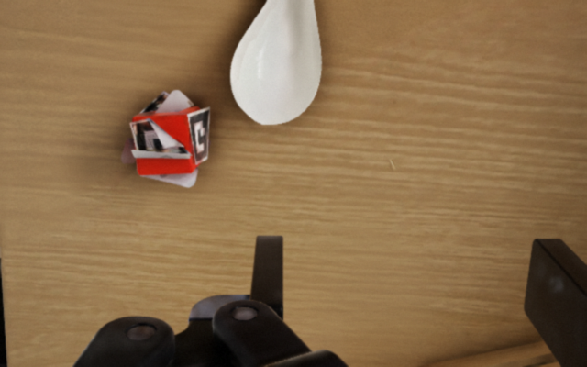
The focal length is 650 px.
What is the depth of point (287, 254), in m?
0.367
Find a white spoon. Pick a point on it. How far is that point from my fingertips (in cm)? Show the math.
Where the fingertips would meet: pixel (402, 261), depth ~ 17.3 cm
White spoon: pixel (289, 61), depth ~ 33.6 cm
Forward = object depth - fingertip depth = 33.6 - 17.3 = 16.3 cm
Right of the fingertips ~ -3.2 cm
Down from the fingertips ~ -8.4 cm
Distance = sqrt(forward**2 + right**2 + down**2) = sqrt(16.3**2 + (-3.2)**2 + (-8.4)**2) = 18.6 cm
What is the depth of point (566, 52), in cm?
33.7
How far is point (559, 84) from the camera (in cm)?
34.1
